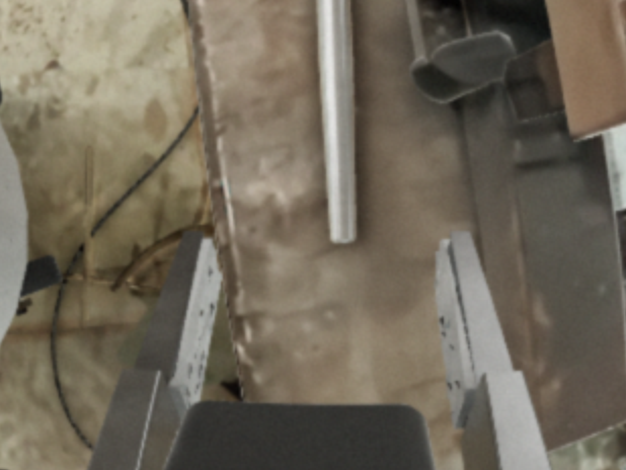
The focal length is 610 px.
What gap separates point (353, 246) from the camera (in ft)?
0.925

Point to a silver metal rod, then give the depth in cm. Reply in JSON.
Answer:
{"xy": [333, 9], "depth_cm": 26.0}

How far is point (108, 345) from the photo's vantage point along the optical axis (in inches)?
38.90

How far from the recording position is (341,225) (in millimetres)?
267

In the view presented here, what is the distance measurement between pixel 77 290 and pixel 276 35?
82.1cm

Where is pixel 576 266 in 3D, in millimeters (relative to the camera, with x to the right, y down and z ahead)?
(108, 15, 238)

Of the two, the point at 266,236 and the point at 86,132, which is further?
the point at 86,132

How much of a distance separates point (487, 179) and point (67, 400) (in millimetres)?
935

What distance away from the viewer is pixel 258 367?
0.281 m

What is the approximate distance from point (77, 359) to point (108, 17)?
58.3 centimetres

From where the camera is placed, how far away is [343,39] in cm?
26.2

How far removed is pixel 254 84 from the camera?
0.274m

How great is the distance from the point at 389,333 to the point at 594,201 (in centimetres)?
11.1

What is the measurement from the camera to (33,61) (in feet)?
3.119

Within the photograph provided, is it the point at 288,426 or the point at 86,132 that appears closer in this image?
the point at 288,426

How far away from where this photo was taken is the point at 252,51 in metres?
0.273

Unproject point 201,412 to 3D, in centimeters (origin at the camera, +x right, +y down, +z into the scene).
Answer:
(-1.1, 1.7, 5.6)
